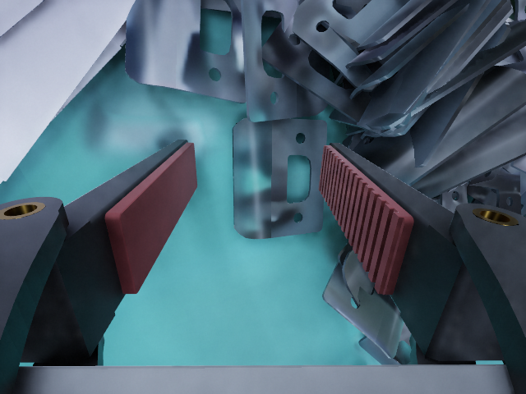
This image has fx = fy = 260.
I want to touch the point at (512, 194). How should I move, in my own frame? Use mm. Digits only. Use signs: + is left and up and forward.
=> (-153, -27, 23)
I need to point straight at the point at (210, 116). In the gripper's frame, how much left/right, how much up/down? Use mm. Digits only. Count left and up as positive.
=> (22, 21)
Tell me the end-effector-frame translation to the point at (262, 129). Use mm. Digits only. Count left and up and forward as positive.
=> (-2, 15, 7)
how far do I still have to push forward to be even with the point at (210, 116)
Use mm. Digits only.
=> 10
